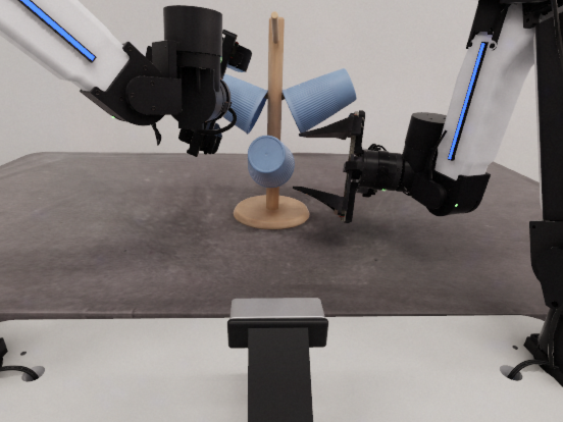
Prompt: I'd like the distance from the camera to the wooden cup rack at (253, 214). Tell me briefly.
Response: Somewhere near 66.2 cm.

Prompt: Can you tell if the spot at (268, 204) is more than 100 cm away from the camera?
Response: No.

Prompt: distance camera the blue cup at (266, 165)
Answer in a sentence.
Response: That's 52.7 cm.

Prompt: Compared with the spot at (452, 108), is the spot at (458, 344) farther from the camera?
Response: No.

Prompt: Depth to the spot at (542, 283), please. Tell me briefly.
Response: About 34.8 cm from the camera.

